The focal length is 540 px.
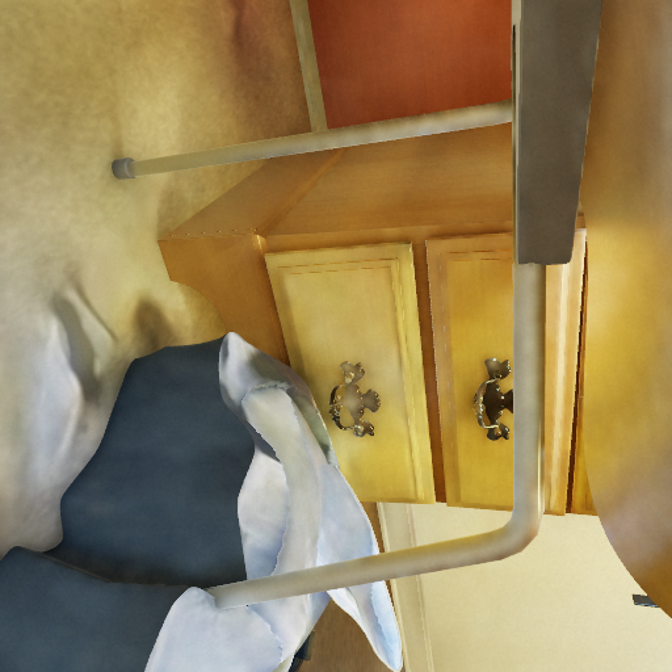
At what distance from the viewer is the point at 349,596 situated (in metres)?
0.513

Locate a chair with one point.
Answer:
(612, 78)

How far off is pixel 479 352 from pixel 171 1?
52.4cm

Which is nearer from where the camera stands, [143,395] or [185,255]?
[143,395]

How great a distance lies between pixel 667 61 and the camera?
21.0 cm

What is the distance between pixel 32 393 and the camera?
1.420ft

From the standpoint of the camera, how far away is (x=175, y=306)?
2.040 feet

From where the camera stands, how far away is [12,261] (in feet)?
1.365

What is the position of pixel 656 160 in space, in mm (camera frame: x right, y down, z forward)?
(127, -69, 214)

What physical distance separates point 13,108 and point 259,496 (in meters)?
0.355

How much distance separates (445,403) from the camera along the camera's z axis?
600 mm

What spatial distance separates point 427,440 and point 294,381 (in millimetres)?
177

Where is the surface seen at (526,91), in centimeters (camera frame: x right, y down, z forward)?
(6.6, -8.5, 18.7)

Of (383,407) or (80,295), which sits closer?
(80,295)

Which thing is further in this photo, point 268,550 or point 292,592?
point 268,550

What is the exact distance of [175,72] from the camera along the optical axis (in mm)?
624

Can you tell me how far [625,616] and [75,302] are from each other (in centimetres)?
175.6

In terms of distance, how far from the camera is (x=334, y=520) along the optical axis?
0.542m
